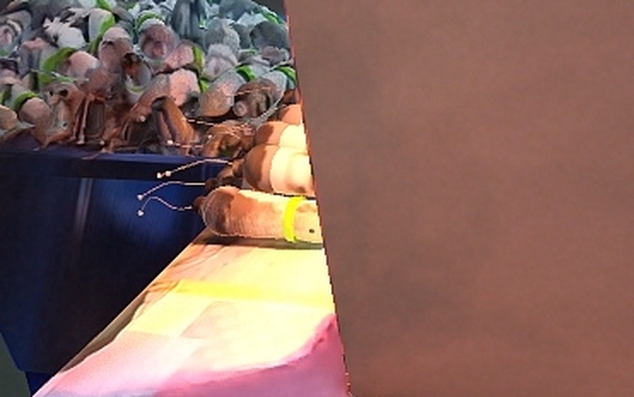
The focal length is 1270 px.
Judging by depth only, is the spot at pixel (x=621, y=248) nearer to the viewer than the spot at pixel (x=89, y=317)? Answer yes or no.
Answer: yes
what is distance of the spot at pixel (x=193, y=113) to the camera
Measure in millimetres.
Answer: 1303 millimeters
What's the distance from my viewpoint to the spot at pixel (x=378, y=368) in millimetres?
Answer: 740 millimeters
What's the distance to the spot at pixel (x=346, y=344) from the camera position in millimetres?
Answer: 742 millimeters
